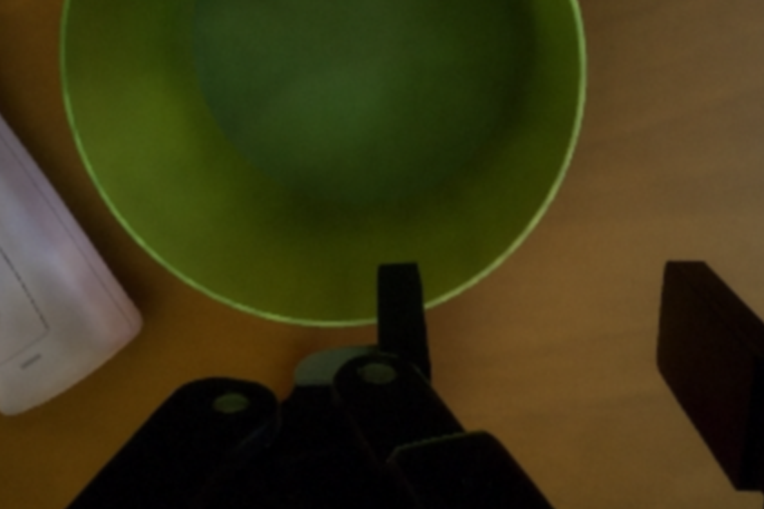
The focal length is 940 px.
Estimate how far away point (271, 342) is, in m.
0.298
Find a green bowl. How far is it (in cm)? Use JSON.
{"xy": [392, 25], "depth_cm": 24.9}
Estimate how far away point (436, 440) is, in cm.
9.9
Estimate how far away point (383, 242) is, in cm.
24.9
